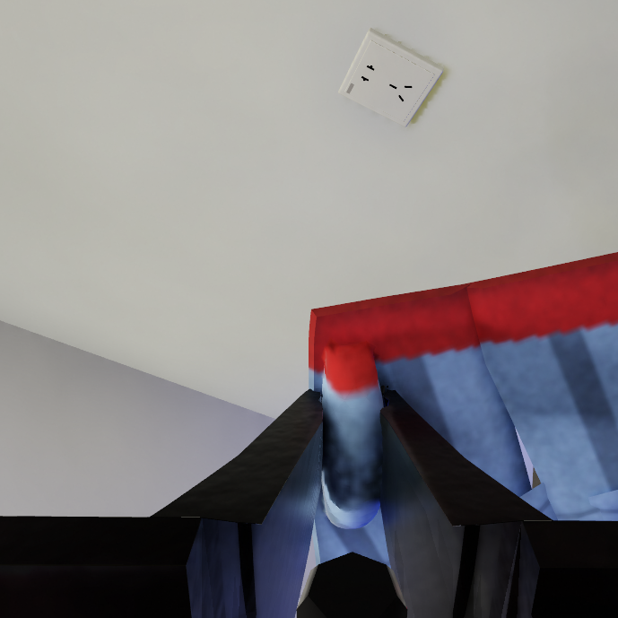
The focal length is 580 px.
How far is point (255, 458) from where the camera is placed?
0.099 m

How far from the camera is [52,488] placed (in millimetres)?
1399

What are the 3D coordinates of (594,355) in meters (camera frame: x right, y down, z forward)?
(0.065, 0.011, 0.126)

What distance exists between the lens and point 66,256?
1143 mm

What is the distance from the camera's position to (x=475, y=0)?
0.514 meters

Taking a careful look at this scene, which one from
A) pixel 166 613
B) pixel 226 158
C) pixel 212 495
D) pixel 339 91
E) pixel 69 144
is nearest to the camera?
pixel 166 613

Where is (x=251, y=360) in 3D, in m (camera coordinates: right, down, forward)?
(-0.126, 0.115, 1.331)

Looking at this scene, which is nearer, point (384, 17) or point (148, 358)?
point (384, 17)

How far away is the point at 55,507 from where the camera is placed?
1.385 metres

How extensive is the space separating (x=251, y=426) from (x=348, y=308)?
4.968 ft

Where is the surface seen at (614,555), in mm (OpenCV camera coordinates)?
(29, 24, 54)

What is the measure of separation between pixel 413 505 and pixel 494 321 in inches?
1.93

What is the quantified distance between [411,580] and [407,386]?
0.044 meters

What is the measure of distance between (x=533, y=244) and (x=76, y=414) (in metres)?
1.175

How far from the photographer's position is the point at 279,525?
90mm

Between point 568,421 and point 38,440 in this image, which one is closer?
point 568,421

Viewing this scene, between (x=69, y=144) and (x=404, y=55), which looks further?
(x=69, y=144)

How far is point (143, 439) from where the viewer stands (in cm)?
150.1

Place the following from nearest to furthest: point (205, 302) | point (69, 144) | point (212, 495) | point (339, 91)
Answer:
point (212, 495) → point (339, 91) → point (69, 144) → point (205, 302)

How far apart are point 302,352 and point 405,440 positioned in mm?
1130

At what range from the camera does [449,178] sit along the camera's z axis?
27.79 inches

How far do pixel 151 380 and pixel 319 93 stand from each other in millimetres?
1094

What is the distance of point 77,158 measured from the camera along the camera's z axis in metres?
0.879
